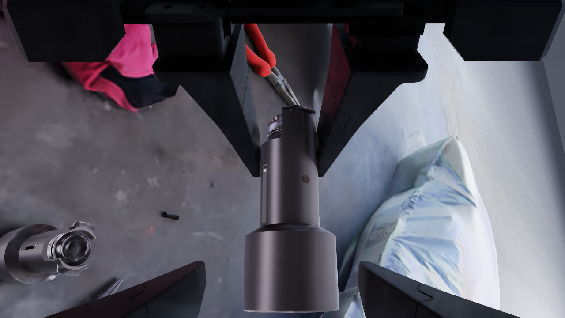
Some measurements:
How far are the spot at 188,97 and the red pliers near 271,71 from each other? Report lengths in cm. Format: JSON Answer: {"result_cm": 15.0}
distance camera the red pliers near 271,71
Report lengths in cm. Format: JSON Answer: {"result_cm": 53.1}
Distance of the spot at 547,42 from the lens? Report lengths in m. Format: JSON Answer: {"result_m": 0.130}
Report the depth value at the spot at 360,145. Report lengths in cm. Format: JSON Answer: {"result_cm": 71.7}
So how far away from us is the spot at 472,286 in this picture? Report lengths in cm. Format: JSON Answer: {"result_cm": 59.2}
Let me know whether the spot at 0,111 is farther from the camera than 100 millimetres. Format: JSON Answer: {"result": true}
